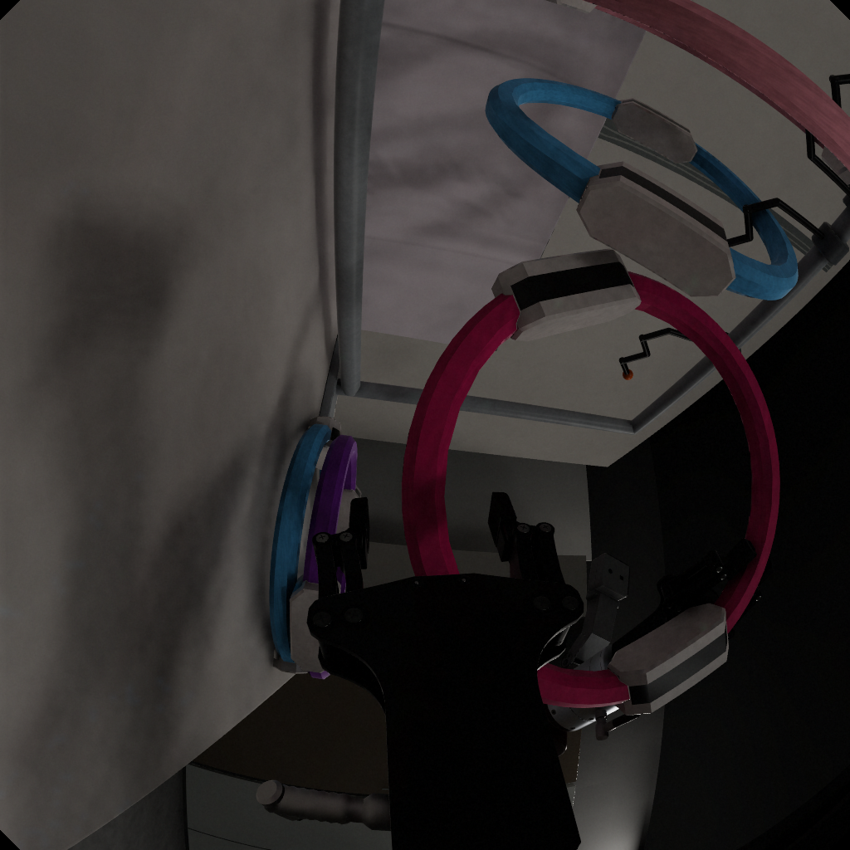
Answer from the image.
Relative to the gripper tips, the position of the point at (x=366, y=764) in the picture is lower.
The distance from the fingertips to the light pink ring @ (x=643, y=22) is 0.25 meters.
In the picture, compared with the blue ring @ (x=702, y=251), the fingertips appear lower.
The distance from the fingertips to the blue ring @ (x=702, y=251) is 0.19 meters.
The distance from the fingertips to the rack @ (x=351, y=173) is 0.25 meters.
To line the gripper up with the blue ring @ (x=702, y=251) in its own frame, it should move 0.14 meters right and 0.12 meters up.
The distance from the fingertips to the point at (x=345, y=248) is 0.26 meters.
